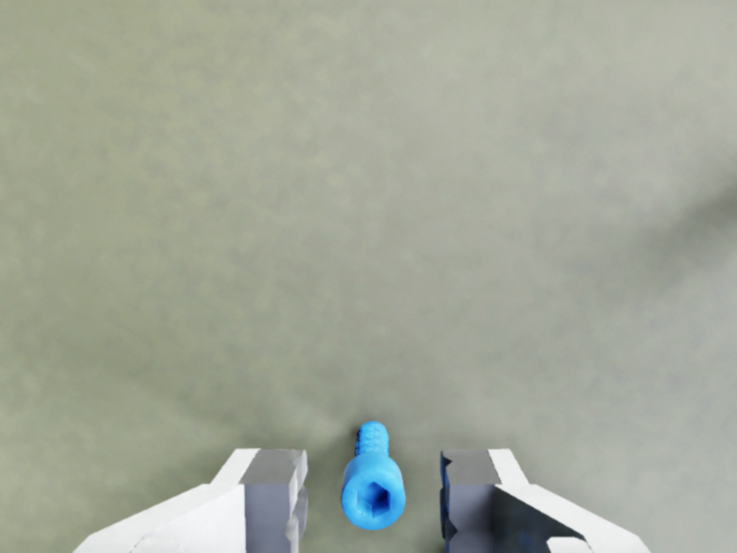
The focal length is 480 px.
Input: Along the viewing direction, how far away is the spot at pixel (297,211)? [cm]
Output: ~11.8 centimeters
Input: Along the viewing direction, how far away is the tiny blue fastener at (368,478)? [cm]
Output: ~9.3 centimeters
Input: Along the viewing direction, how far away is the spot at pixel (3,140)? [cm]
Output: ~12.0 centimeters
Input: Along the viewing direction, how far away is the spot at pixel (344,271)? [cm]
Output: ~11.9 centimeters
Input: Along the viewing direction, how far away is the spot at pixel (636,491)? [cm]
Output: ~12.0 centimeters
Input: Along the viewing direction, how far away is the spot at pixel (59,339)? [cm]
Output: ~12.4 centimeters
